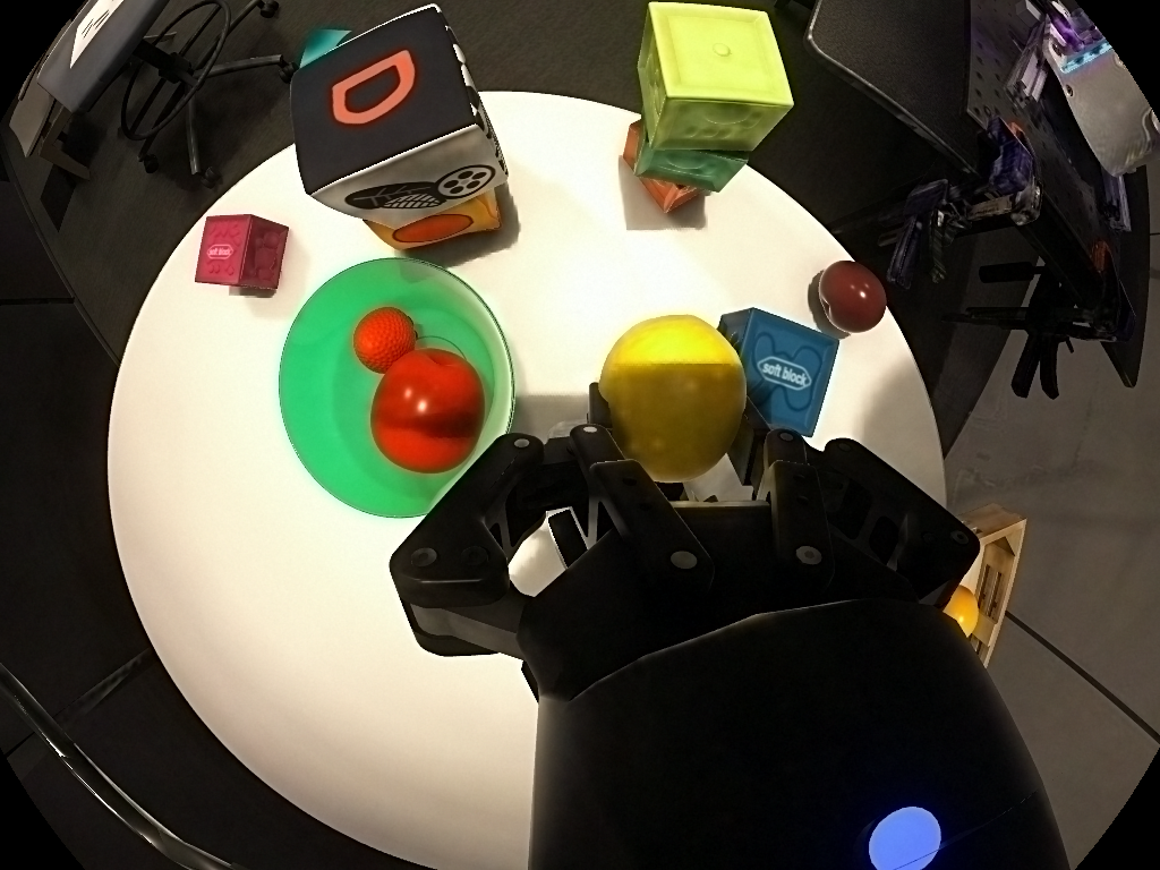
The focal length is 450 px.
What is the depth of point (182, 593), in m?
0.368
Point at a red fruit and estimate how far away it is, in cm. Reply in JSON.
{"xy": [437, 402], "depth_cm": 24.7}
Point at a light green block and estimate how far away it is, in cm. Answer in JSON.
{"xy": [733, 79], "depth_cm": 13.5}
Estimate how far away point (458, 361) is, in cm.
27.2
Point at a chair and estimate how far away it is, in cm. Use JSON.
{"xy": [188, 105], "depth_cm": 73.0}
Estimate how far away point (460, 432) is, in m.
0.260
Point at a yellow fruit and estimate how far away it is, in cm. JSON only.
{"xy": [680, 437], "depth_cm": 13.7}
